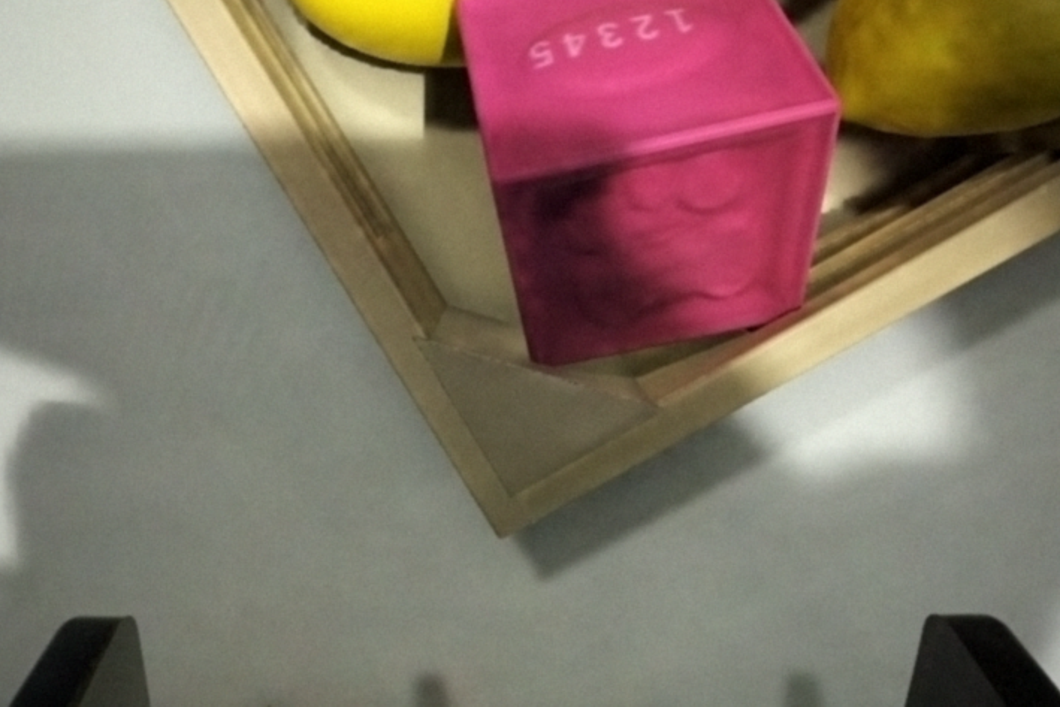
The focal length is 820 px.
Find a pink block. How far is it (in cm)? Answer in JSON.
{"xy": [686, 148], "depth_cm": 12.6}
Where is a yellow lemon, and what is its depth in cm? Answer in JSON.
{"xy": [1017, 32], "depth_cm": 14.1}
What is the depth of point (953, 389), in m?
0.21
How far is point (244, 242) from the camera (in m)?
0.21
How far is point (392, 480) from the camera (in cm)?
21.3
